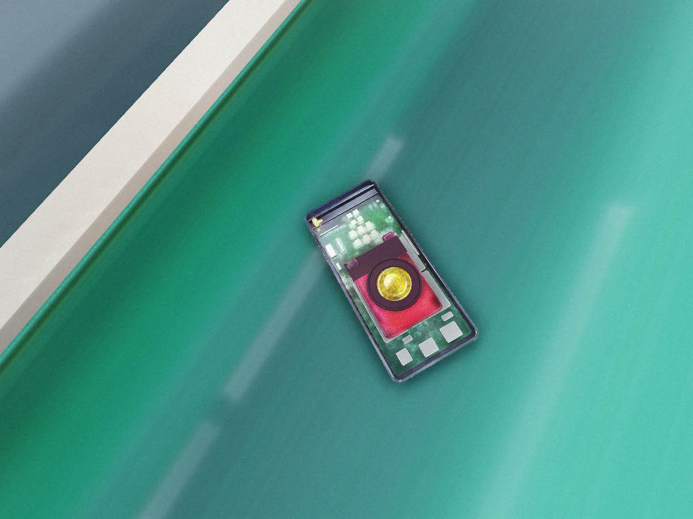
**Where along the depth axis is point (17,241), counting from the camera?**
21.3 centimeters

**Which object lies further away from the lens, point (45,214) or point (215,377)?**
point (45,214)

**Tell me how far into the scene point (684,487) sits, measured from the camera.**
12.9 centimeters

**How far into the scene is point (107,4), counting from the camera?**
29.8 centimeters

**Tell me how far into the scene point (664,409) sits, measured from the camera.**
13.9 centimeters

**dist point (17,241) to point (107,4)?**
25.2 centimeters

